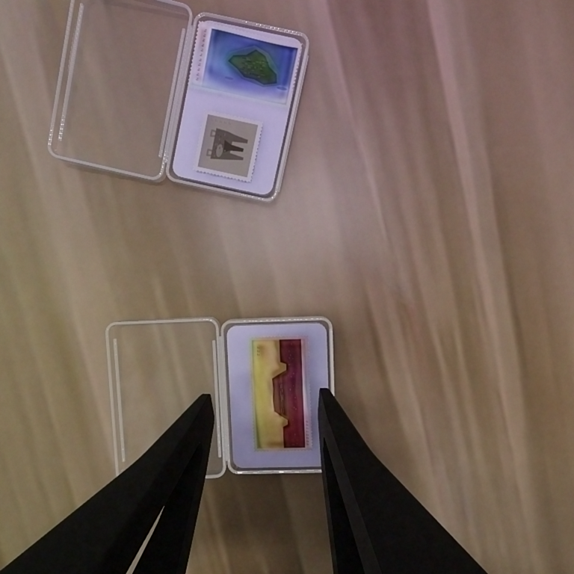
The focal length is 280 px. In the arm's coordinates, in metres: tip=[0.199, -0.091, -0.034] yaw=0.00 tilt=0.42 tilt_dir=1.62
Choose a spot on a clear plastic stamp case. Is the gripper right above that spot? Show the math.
Clear plastic stamp case: at (130, 112)
Where the gripper would land: (273, 363)
Error right in the picture: about -0.072 m
Error up in the picture: about 0.128 m
Picture right, in the arm's axes = (cos(yaw), sin(yaw)) = (cos(0.00), sin(0.00)) = (1.000, 0.000)
Picture up, in the arm's axes = (-sin(yaw), cos(yaw)) = (0.000, 1.000)
Move = error right * picture right + error up * picture up = -0.072 * (1.000, 0.000) + 0.128 * (0.000, 1.000) = (-0.072, 0.128) m
New position = tip + move = (0.199, -0.091) + (-0.072, 0.128) = (0.127, 0.037) m
Length of the move = sqrt((-0.072)^2 + 0.128^2) = 0.147 m
Lined up (within 0.02 m)? 0.147 >= 0.02, so no
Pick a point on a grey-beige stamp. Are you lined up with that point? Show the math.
Grey-beige stamp: at (231, 135)
Where the gripper would land: (273, 363)
Error right in the picture: about -0.020 m
Error up in the picture: about 0.114 m
Picture right, in the arm's axes = (cos(yaw), sin(yaw)) = (cos(0.00), sin(0.00)) = (1.000, 0.000)
Picture up, in the arm's axes = (-sin(yaw), cos(yaw)) = (0.000, 1.000)
Move = error right * picture right + error up * picture up = -0.020 * (1.000, 0.000) + 0.114 * (0.000, 1.000) = (-0.020, 0.114) m
New position = tip + move = (0.199, -0.091) + (-0.020, 0.114) = (0.179, 0.023) m
Length of the move = sqrt((-0.020)^2 + 0.114^2) = 0.116 m
Lined up (within 0.02 m)? 0.116 >= 0.02, so no
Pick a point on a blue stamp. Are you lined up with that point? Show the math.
Blue stamp: at (271, 73)
Where the gripper would land: (273, 363)
Error right in the picture: about 0.000 m
Error up in the picture: about 0.143 m
Picture right, in the arm's axes = (cos(yaw), sin(yaw)) = (cos(0.00), sin(0.00)) = (1.000, 0.000)
Picture up, in the arm's axes = (-sin(yaw), cos(yaw)) = (0.000, 1.000)
Move = error right * picture right + error up * picture up = 0.000 * (1.000, 0.000) + 0.143 * (0.000, 1.000) = (0.000, 0.143) m
New position = tip + move = (0.199, -0.091) + (0.000, 0.143) = (0.199, 0.052) m
Length of the move = sqrt(0.000^2 + 0.143^2) = 0.143 m
Lined up (within 0.02 m)? 0.143 >= 0.02, so no
